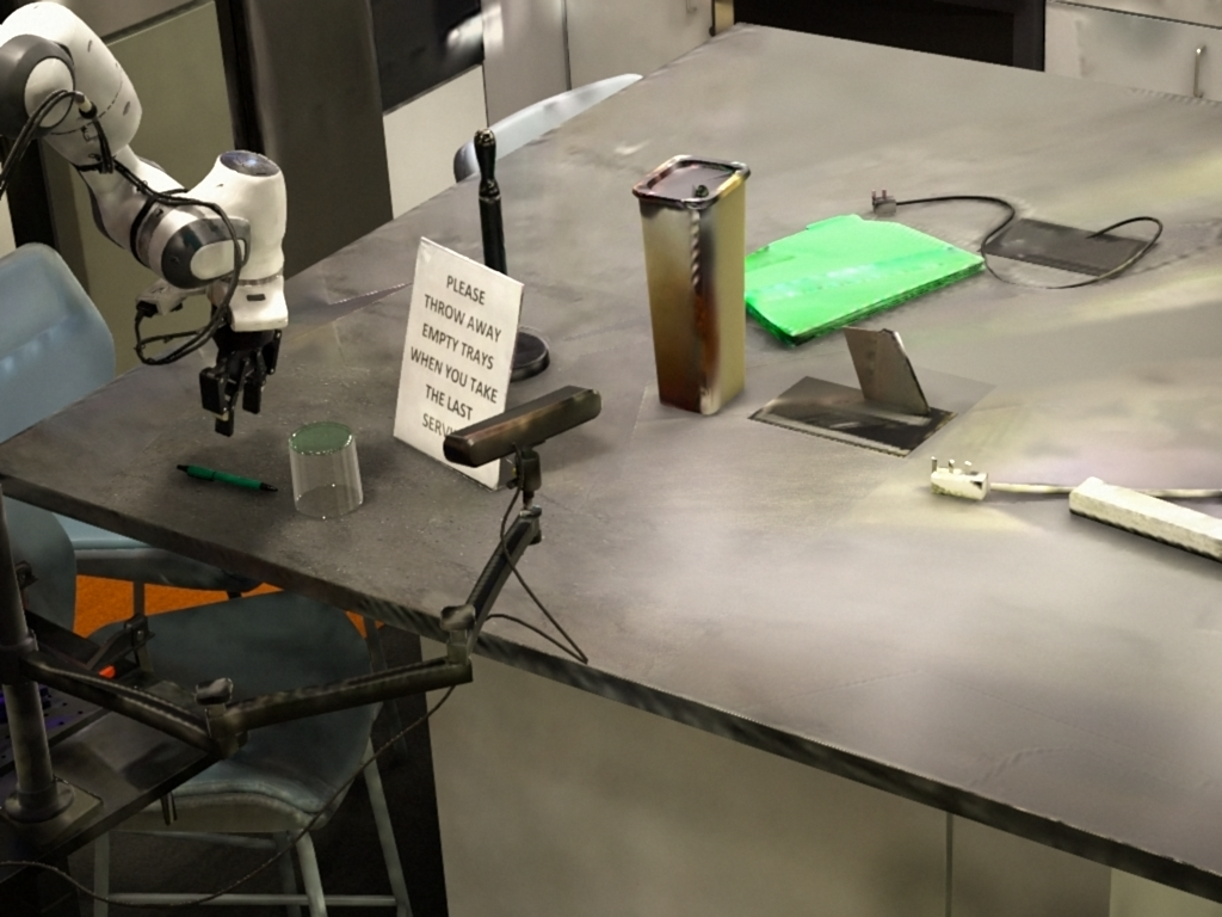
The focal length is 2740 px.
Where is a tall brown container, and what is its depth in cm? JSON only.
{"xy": [692, 275], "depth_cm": 330.8}
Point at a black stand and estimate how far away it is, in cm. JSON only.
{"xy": [494, 229], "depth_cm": 346.6}
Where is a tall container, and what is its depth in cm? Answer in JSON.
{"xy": [685, 183], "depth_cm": 331.9}
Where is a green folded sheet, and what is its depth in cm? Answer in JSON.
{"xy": [825, 271], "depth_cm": 372.6}
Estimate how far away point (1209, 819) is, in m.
2.618
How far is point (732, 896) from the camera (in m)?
3.439
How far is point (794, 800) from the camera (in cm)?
330.4
